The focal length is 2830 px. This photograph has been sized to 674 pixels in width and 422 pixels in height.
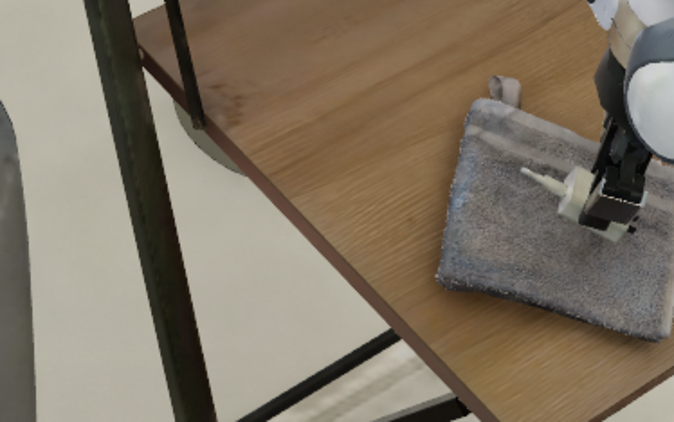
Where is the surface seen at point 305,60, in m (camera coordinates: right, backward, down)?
(-0.023, -2.102, -0.112)

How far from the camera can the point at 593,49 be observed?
2.19 metres

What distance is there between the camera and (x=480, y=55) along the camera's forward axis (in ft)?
7.06

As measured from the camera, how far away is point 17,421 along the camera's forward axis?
1.78 metres

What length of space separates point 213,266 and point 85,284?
139mm

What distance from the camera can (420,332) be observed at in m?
1.96

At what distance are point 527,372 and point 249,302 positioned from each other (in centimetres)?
92.9

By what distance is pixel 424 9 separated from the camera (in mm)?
2169

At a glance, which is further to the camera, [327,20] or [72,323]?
[72,323]

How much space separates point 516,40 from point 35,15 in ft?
3.24

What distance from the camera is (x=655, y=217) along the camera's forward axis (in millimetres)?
2068

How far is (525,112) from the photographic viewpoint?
2.09 metres

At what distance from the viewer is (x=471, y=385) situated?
1.94m

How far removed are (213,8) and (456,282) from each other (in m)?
0.30

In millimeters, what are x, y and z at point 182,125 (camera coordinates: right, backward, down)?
(-163, -2995, -91)

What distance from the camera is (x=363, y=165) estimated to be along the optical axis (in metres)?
2.05

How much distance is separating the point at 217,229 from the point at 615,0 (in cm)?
113.6

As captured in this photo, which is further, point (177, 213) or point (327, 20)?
point (177, 213)

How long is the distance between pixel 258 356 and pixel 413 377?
16.1 centimetres

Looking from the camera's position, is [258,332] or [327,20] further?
[258,332]

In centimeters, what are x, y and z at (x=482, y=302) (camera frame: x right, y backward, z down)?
(10.2, -199.4, 6.4)
